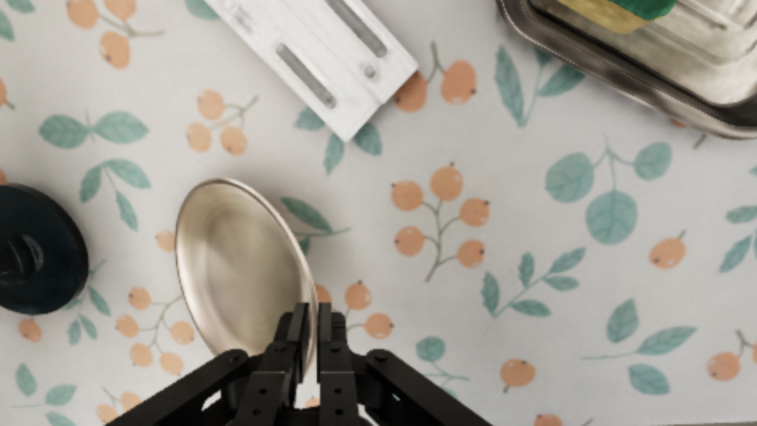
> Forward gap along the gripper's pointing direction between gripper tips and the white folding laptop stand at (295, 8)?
61 millimeters
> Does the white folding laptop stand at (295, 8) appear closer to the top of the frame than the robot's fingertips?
yes
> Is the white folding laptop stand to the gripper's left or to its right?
left
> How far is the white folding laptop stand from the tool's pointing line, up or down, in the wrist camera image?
160 millimeters up
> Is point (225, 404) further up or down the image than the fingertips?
down
